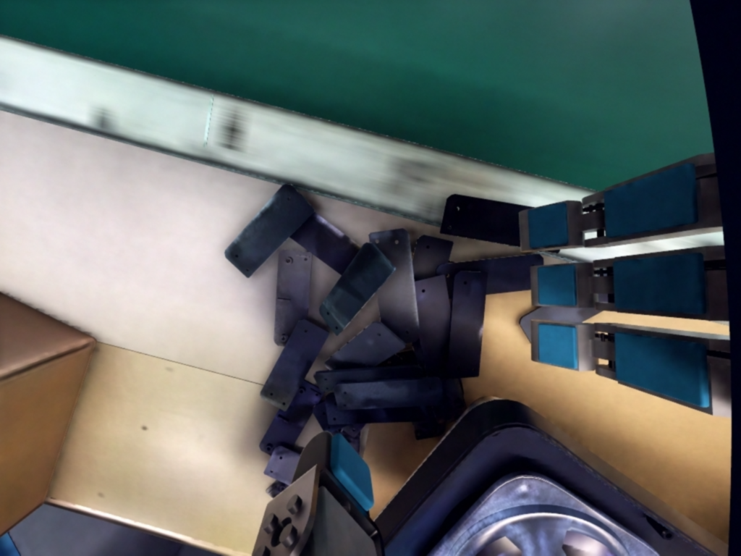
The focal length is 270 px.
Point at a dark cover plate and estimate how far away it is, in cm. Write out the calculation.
Pixel: (496, 223)
Edges: (483, 240), (490, 199)
Size in the image = √((490 − 483)² + (240 − 199)²) = 42 px
True size ≈ 2.8 cm
Distance = focal length × true size / size in the image = 270 × 2.8 / 42 = 18.0 cm
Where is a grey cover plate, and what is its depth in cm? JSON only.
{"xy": [376, 348], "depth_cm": 19.4}
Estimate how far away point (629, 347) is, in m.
0.118
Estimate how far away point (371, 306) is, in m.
0.226
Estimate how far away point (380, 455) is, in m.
0.246
